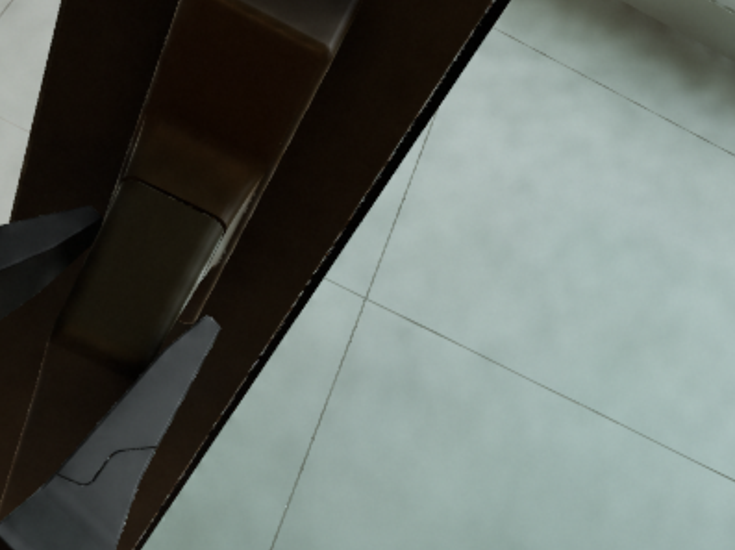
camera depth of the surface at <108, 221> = 23.6 centimeters
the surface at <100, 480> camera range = 20.3 centimeters
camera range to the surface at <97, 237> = 23.6 centimeters
